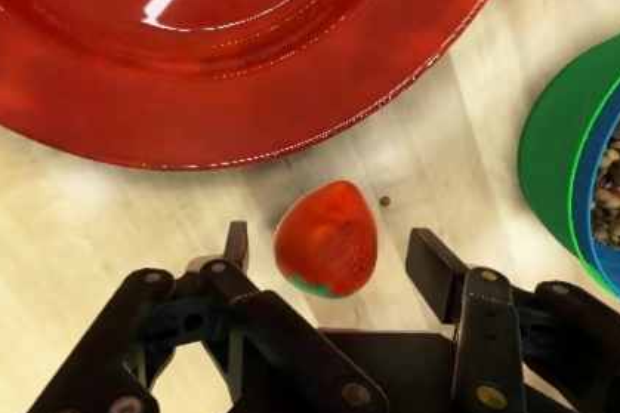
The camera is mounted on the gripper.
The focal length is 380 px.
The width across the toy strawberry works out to 4 centimeters.
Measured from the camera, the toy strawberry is 14 centimeters away.
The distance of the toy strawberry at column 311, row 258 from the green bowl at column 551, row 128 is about 11 centimeters.
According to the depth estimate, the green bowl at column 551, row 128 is 15 centimeters from the camera.
